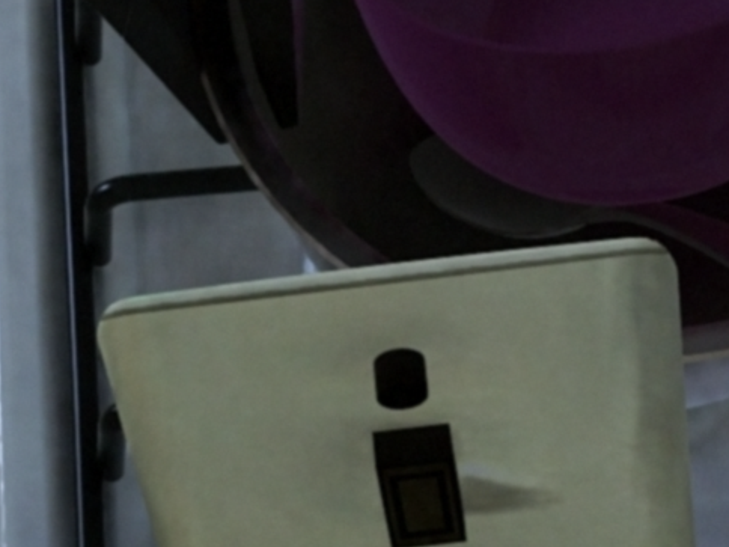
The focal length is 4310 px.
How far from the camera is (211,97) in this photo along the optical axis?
872mm

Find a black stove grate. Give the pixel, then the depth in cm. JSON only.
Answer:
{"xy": [80, 45], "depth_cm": 105.7}

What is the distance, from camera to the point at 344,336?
0.566 m

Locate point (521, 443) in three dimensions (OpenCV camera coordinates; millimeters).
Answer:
(22, 23, 594)

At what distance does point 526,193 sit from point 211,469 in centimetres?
36.7

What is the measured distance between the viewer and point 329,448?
591 mm

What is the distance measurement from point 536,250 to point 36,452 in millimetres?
472

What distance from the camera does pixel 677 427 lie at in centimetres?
58.7

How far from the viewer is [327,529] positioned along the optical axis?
61.1 cm

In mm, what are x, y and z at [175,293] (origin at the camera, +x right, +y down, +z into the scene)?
(-24, 2, 549)

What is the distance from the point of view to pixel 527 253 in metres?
0.546

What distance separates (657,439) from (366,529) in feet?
0.150

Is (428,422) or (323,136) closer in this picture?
(428,422)

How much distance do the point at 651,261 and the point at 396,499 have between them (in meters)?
0.061

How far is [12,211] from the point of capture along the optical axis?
103.9 cm

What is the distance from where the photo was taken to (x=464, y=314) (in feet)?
1.848
